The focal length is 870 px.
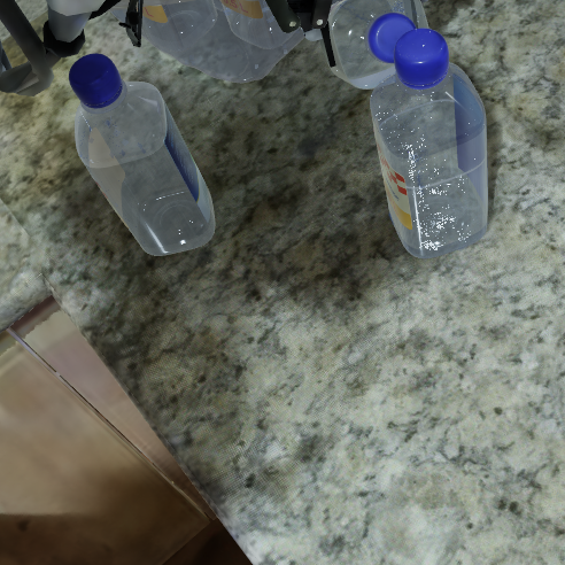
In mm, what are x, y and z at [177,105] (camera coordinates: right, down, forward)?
(-91, -154, 743)

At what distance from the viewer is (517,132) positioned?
2.153ft

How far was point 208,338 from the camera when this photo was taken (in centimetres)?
62.5

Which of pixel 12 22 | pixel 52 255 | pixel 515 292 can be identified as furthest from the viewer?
pixel 52 255

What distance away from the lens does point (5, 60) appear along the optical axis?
0.24 meters

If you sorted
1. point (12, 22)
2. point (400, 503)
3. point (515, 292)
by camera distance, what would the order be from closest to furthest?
1. point (12, 22)
2. point (400, 503)
3. point (515, 292)

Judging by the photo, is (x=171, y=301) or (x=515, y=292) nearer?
(x=515, y=292)

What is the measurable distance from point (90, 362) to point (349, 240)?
1.162 feet

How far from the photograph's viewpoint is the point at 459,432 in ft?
1.82

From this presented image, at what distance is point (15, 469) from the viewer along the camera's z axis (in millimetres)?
911

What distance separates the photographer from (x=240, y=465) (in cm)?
57.5

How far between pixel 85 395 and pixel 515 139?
0.51 m

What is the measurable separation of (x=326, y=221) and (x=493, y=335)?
0.498ft

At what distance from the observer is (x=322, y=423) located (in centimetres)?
57.7

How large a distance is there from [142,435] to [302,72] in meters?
0.51

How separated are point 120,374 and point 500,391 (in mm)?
265

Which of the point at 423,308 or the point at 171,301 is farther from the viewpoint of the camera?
the point at 171,301

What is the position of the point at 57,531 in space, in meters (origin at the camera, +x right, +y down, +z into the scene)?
(-0.268, 0.296, 1.052)

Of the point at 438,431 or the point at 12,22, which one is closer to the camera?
the point at 12,22

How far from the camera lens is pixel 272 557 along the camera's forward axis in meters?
0.54

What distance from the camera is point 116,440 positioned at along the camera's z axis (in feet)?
3.29

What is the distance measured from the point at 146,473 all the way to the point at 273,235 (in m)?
0.55

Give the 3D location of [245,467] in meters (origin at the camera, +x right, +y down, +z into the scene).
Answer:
(-0.024, 0.120, 0.573)
